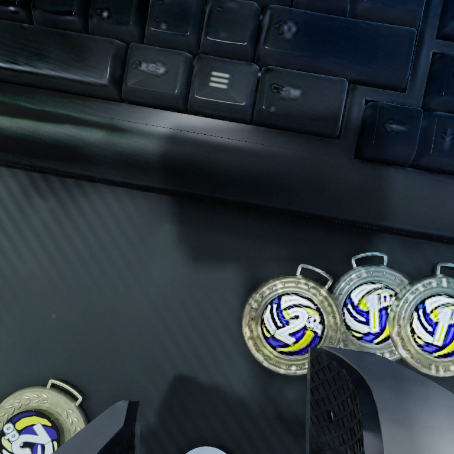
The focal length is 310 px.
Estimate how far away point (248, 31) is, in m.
0.099
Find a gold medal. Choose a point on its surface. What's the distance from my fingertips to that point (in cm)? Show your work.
Where the fingertips would meet: at (223, 418), depth ≈ 8.7 cm
Gold medal: at (299, 316), depth ≈ 11.1 cm
Forward = object depth - fingertip depth = 11.1 - 8.7 = 2.4 cm
Right of the fingertips ≈ 2.7 cm
Down from the fingertips ≈ -2.1 cm
Straight-line distance = sqrt(forward^2 + right^2 + down^2) = sqrt(2.4^2 + 2.7^2 + (-2.1)^2) = 4.2 cm
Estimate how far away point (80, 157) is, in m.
0.110
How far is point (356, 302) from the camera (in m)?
0.113
